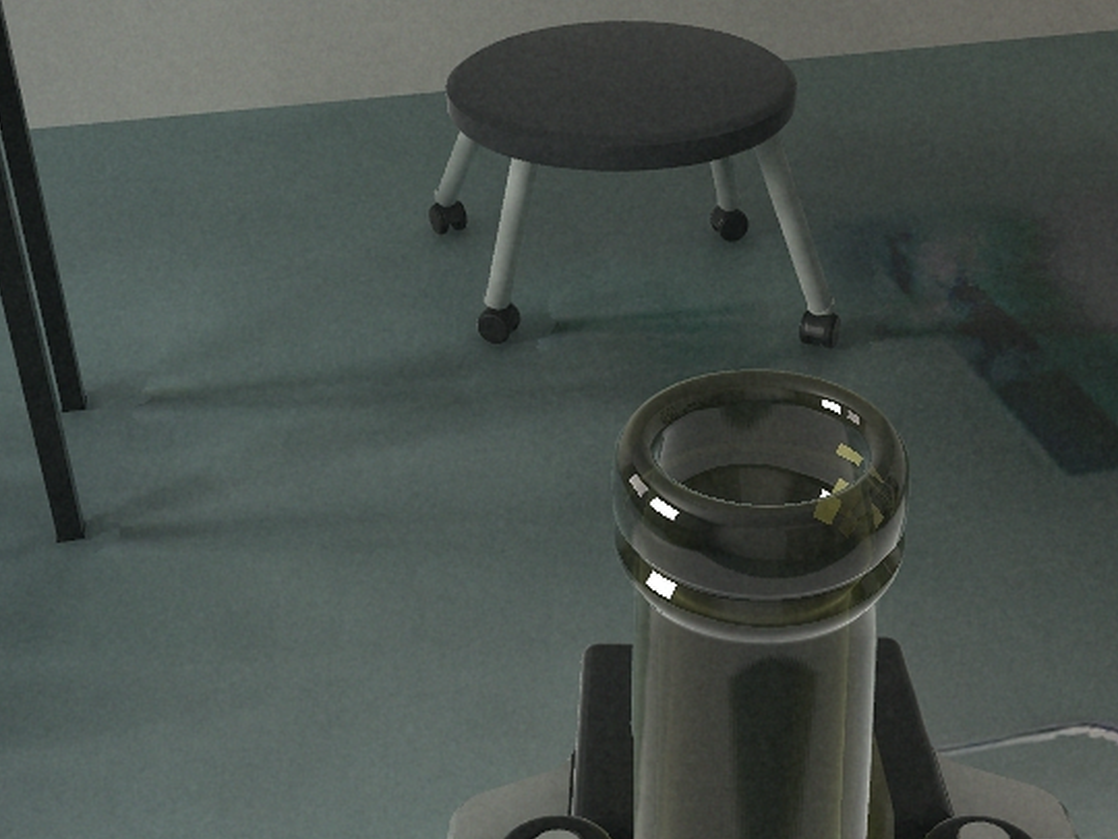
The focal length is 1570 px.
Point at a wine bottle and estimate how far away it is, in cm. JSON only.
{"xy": [752, 721], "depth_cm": 15.7}
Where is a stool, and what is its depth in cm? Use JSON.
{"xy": [649, 67], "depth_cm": 212.0}
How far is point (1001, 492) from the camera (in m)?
2.064
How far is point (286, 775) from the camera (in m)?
1.629
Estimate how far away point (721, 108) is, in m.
1.988
